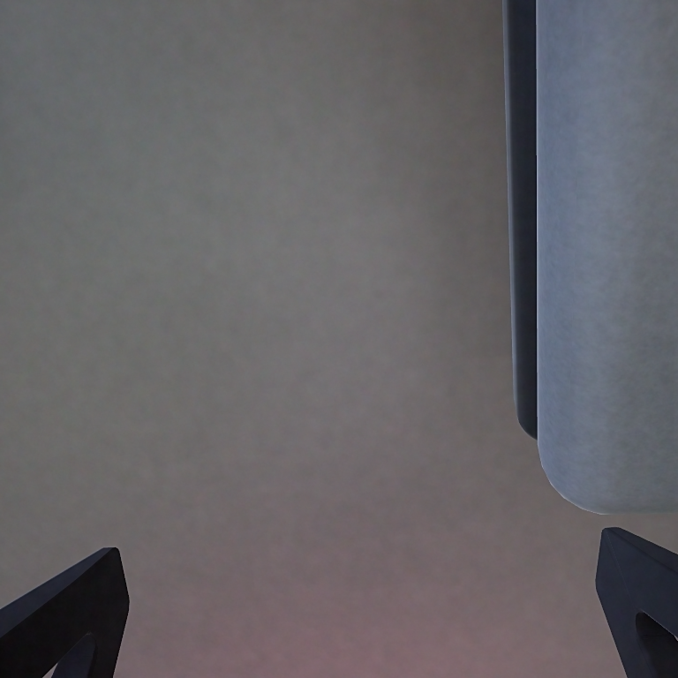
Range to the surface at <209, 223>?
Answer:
~51.5cm
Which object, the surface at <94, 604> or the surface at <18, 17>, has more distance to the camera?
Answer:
the surface at <18, 17>
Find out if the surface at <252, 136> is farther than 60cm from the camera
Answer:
nope
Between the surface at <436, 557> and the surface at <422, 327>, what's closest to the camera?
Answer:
the surface at <422, 327>
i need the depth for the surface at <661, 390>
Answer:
~31.2cm
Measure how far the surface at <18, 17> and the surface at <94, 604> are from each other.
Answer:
~49.1cm
